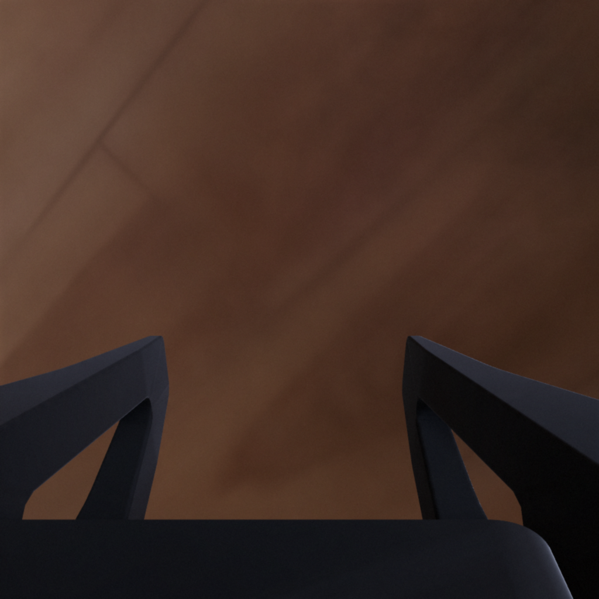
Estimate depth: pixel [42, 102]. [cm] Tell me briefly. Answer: Depth: 36.0 centimeters.
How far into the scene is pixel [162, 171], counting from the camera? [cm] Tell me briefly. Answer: Maybe 36.1 centimeters.
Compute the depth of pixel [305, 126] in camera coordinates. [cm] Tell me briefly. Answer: Approximately 33.3 centimeters.
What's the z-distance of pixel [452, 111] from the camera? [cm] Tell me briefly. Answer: Close to 31.5 centimeters.
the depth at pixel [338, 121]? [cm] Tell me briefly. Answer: Somewhere near 32.9 centimeters.
